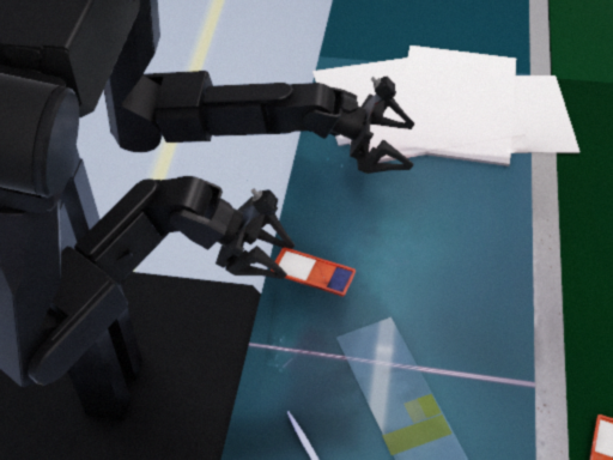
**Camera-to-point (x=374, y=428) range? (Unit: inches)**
Roughly 45.8 inches.

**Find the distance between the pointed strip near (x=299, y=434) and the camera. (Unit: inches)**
Roughly 45.2 inches.

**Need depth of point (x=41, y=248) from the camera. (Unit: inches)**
Roughly 38.9 inches.

